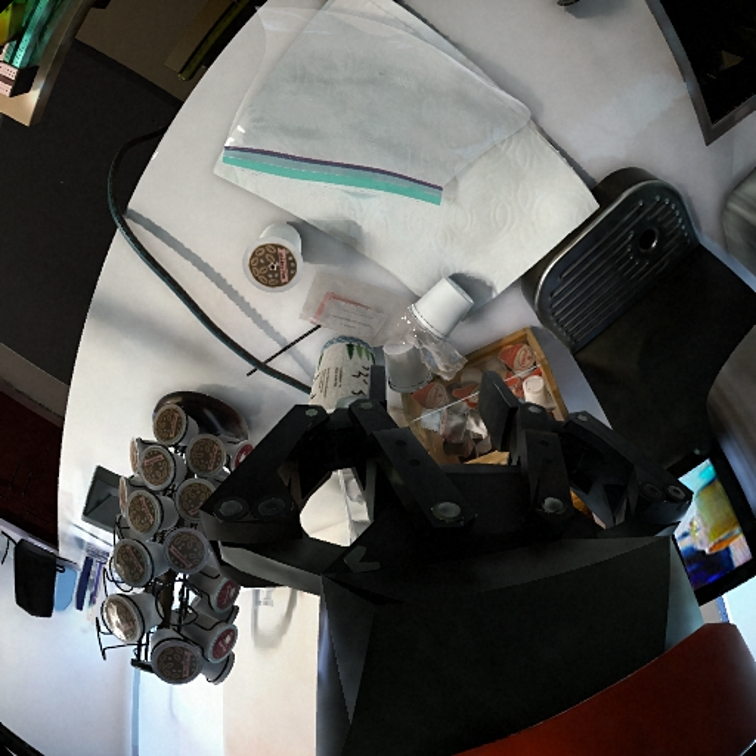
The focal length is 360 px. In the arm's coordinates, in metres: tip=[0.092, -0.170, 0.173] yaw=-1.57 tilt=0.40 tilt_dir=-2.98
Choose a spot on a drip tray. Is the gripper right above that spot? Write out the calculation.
Drip tray: at (612, 188)
Where the gripper would land: (394, 233)
Offset right in the picture ≈ 0.184 m
Offset up in the picture ≈ 0.079 m
Picture right, in the arm's axes = (cos(yaw), sin(yaw)) = (cos(-1.57), sin(-1.57)) = (0.001, -1.000)
Picture up, in the arm's axes = (-sin(yaw), cos(yaw)) = (1.000, 0.001)
Move = offset right * picture right + offset up * picture up = 0.184 * (0.001, -1.000) + 0.079 * (1.000, 0.001) = (0.079, -0.184) m
Goal = tip + move = (0.092, -0.170) + (0.079, -0.184) = (0.171, -0.354) m
Length of the move = sqrt(0.079^2 + (-0.184)^2) = 0.200 m
Lined up (within 0.02 m)? 0.200 >= 0.02, so no
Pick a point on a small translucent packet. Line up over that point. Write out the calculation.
Small translucent packet: at (328, 303)
Where the gripper would land: (394, 233)
Offset right in the picture ≈ -0.059 m
Offset up in the picture ≈ -0.071 m
Picture right, in the arm's axes = (cos(yaw), sin(yaw)) = (cos(-1.57), sin(-1.57)) = (0.001, -1.000)
Picture up, in the arm's axes = (-sin(yaw), cos(yaw)) = (1.000, 0.001)
Move = offset right * picture right + offset up * picture up = -0.059 * (0.001, -1.000) + (-0.071) * (1.000, 0.001) = (-0.071, 0.059) m
Goal = tip + move = (0.092, -0.170) + (-0.071, 0.059) = (0.021, -0.111) m
Length of the move = sqrt((-0.071)^2 + 0.059^2) = 0.092 m
Lined up before moving (within 0.02 m)? 0.092 >= 0.02, so no
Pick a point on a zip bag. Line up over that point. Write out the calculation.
Zip bag: at (322, 74)
Where the gripper would land: (394, 233)
Offset right in the picture ≈ -0.062 m
Offset up in the picture ≈ 0.135 m
Picture right, in the arm's axes = (cos(yaw), sin(yaw)) = (cos(-1.57), sin(-1.57)) = (0.001, -1.000)
Picture up, in the arm's axes = (-sin(yaw), cos(yaw)) = (1.000, 0.001)
Move = offset right * picture right + offset up * picture up = -0.062 * (0.001, -1.000) + 0.135 * (1.000, 0.001) = (0.135, 0.062) m
Goal = tip + move = (0.092, -0.170) + (0.135, 0.062) = (0.227, -0.108) m
Length of the move = sqrt(0.135^2 + 0.062^2) = 0.149 m
Lined up before moving (within 0.02 m)? 0.149 >= 0.02, so no
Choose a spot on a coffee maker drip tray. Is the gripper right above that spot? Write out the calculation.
Coffee maker drip tray: at (585, 296)
Where the gripper would land: (394, 233)
Offset right in the picture ≈ 0.183 m
Offset up in the picture ≈ -0.026 m
Picture right, in the arm's axes = (cos(yaw), sin(yaw)) = (cos(-1.57), sin(-1.57)) = (0.001, -1.000)
Picture up, in the arm's axes = (-sin(yaw), cos(yaw)) = (1.000, 0.001)
Move = offset right * picture right + offset up * picture up = 0.183 * (0.001, -1.000) + (-0.026) * (1.000, 0.001) = (-0.026, -0.183) m
Goal = tip + move = (0.092, -0.170) + (-0.026, -0.183) = (0.066, -0.353) m
Length of the move = sqrt((-0.026)^2 + (-0.183)^2) = 0.185 m
Lined up (within 0.02 m)? 0.185 >= 0.02, so no
